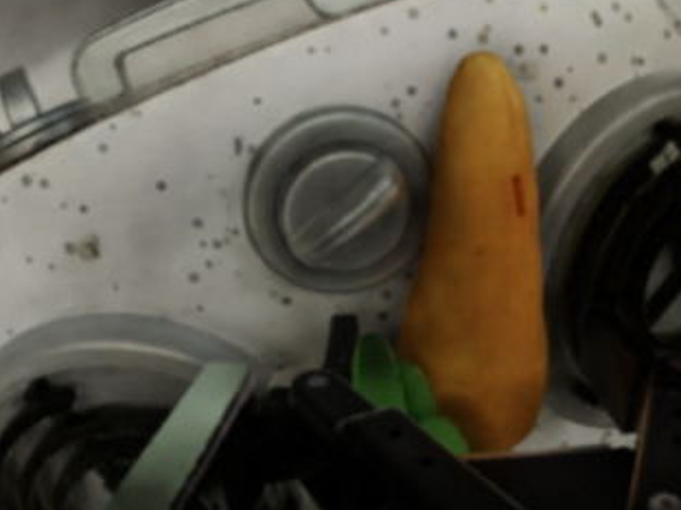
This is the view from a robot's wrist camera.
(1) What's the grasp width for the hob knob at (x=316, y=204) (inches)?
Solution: About 1.3 inches
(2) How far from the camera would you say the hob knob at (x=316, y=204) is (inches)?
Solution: About 5.7 inches
